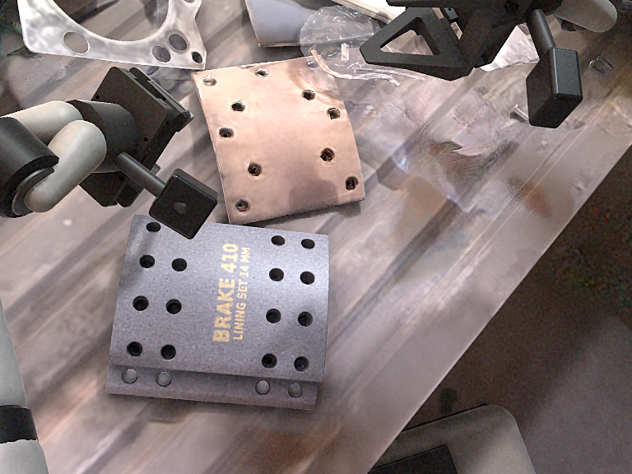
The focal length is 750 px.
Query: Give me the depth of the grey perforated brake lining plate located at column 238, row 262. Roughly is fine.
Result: 0.73 metres.
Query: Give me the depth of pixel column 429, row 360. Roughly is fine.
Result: 0.77 metres.
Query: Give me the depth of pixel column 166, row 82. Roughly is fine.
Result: 0.84 metres.
